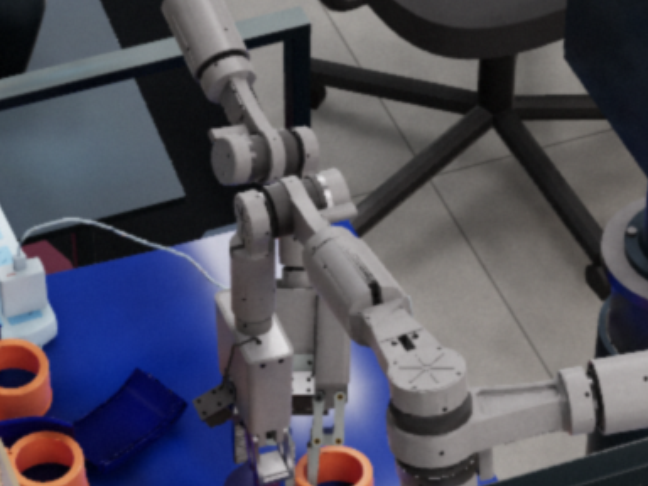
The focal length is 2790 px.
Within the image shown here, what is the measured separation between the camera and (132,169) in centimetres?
306.9

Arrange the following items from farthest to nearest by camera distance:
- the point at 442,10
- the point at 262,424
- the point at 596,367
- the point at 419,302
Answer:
1. the point at 419,302
2. the point at 442,10
3. the point at 262,424
4. the point at 596,367

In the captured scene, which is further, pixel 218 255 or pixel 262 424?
pixel 218 255

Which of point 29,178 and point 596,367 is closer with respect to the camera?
point 596,367

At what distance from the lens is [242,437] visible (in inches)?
102.50

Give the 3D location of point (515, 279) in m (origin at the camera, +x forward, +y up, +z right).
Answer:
(4.001, -0.052, 0.273)

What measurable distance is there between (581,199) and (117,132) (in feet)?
3.871

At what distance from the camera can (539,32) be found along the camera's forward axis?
3707 mm

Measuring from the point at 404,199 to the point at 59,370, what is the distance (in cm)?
125.0

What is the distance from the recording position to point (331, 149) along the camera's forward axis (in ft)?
13.799

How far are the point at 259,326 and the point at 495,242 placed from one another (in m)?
1.637

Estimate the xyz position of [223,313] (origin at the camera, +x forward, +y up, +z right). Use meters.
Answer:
(2.480, -0.062, -0.089)

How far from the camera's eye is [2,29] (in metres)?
3.113

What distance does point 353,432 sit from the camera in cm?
277.9

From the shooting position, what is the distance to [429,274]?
13.153 feet

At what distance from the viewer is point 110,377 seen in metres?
2.835

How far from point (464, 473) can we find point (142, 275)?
827 mm

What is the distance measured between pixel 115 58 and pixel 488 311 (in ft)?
4.053

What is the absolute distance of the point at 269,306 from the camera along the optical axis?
243.6cm

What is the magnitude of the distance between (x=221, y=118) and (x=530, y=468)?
828mm

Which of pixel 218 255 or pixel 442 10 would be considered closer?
pixel 218 255

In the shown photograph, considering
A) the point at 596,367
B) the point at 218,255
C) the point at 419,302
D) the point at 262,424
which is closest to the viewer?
the point at 596,367

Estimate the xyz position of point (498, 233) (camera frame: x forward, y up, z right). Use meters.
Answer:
(4.071, 0.014, 0.254)
